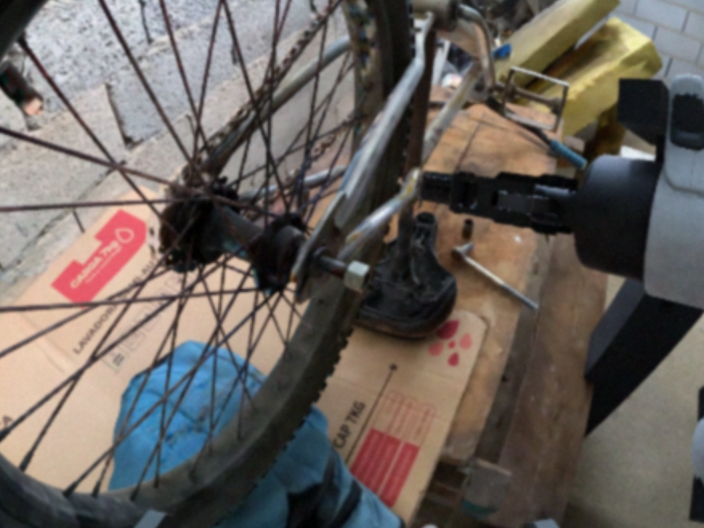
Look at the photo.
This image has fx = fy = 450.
1. How far is the silver ratchet wrench at <459, 255> from the spot at <634, 105> in centimetres? Write numbers in words.
sixty-two centimetres
2. How far is the spot at <109, 366> from the spot at <257, 456> in centimetres? Write numbers in words.
forty-four centimetres
3. How far is the spot at <616, 397> from the spot at <680, 288> in centimetres? Write numbers in words.
ninety-nine centimetres
4. How far is the spot at <202, 411> from the spot at <398, 316> in centimetres? Write numbers in words.
thirty-four centimetres
5. Distance of the silver ratchet wrench at <459, 255> from the lens in centimetres? Write numbers in words.
eighty-two centimetres
